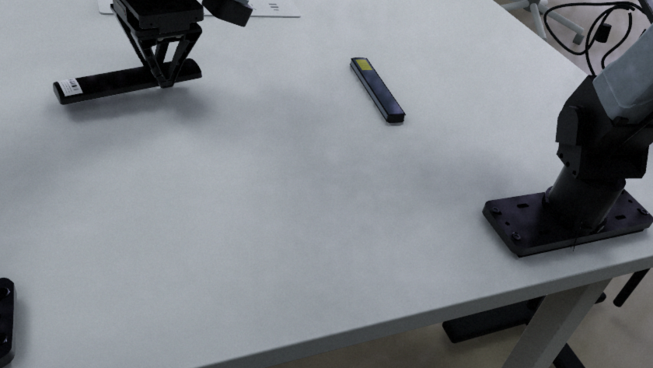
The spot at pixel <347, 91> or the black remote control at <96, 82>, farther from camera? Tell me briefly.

The spot at pixel <347, 91>, it's more distant.

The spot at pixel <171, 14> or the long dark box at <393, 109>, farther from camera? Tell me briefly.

The long dark box at <393, 109>, it's more distant.

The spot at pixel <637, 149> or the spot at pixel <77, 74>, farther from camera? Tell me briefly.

The spot at pixel <77, 74>, it's more distant.

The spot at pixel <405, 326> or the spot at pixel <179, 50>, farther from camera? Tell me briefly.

The spot at pixel <179, 50>, it's more distant.

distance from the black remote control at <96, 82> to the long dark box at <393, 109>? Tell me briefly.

Close to 13.3in.

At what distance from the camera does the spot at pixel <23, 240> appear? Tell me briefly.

Depth: 19.1in.

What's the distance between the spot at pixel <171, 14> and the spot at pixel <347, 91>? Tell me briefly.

It comes to 10.1in.

